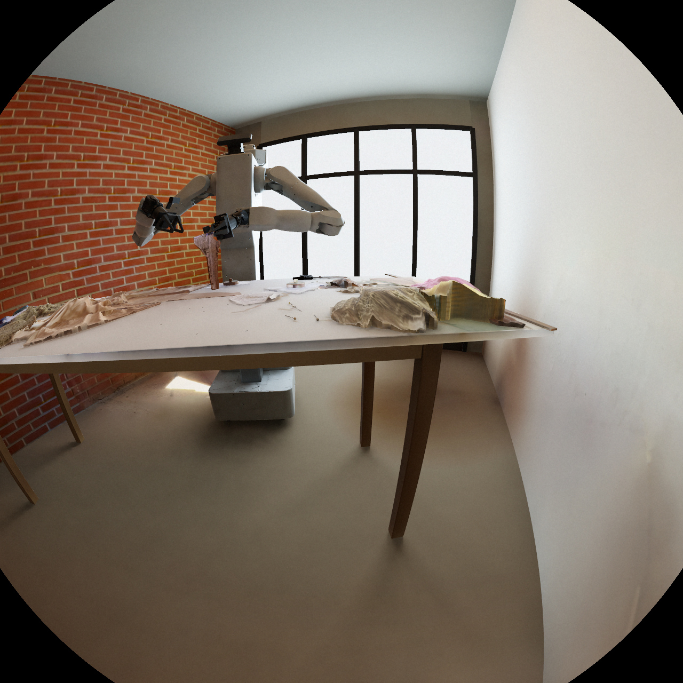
Query: How long would a straight line from the large brown fabric at 147,298 to the yellow cloth at 471,304 be? Round it.
Result: 1.1m
Query: Next, the distance between the spot at pixel 188,223 and the spot at pixel 249,407. Round it.
Result: 2.1m
Query: How much distance separates the camera from the spot at pixel 137,204? Round it.
Result: 1.8m
Query: depth of the spot at pixel 188,223 relative to the yellow cloth at 471,304, how much more
Round it.
Result: 1.8m
Query: The spot at pixel 164,233 from the spot at pixel 164,200, distance? Round it.
Result: 0.3m
